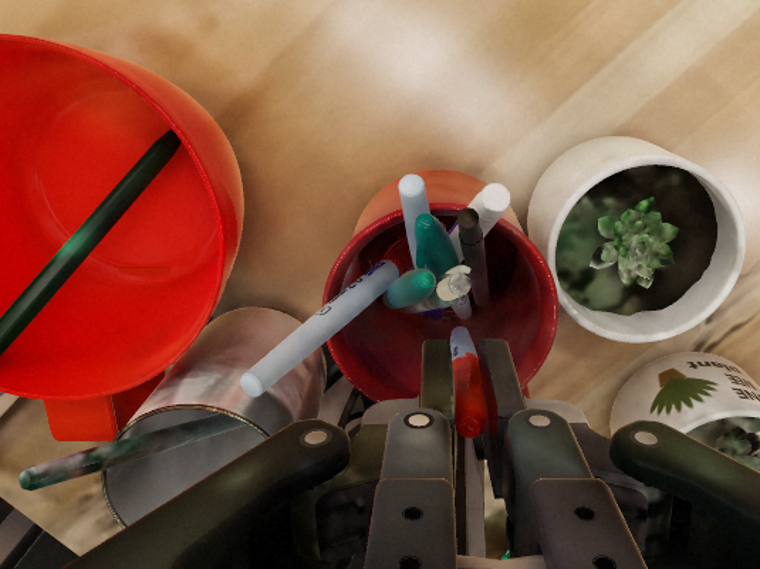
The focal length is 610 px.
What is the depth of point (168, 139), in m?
0.268
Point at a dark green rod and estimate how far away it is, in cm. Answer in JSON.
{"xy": [29, 308], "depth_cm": 23.9}
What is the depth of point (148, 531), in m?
0.087
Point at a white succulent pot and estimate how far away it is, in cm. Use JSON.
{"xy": [620, 210], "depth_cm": 26.1}
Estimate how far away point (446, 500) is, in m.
0.088
